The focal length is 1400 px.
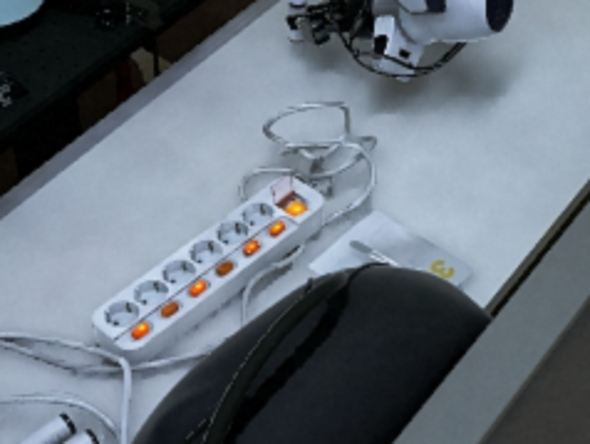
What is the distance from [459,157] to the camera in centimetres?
180.0

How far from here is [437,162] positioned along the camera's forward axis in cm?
179.3

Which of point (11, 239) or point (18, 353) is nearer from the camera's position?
point (18, 353)

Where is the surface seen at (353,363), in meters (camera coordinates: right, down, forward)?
(0.040, 0.097, 0.970)

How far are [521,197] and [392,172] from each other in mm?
167

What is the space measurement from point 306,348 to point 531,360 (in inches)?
6.88

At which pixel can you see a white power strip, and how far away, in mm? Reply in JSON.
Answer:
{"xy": [174, 308], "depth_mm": 1560}

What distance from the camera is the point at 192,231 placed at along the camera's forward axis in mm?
1706

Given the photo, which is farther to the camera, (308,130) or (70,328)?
(308,130)

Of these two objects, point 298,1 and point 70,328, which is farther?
point 298,1

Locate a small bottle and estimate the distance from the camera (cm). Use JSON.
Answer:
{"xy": [65, 427], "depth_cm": 143.1}

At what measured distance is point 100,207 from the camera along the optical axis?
1740mm

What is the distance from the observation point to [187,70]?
194.1 cm

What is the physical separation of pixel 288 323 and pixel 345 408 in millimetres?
82

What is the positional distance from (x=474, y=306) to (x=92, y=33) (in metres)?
1.01

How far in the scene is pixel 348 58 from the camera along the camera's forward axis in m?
1.96

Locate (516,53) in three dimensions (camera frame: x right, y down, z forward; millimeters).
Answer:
(314, -238, 1963)

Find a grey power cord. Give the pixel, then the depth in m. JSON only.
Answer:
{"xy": [73, 365], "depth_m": 1.540}

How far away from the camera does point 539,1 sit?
205.8 cm

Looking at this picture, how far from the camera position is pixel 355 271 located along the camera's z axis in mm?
1049
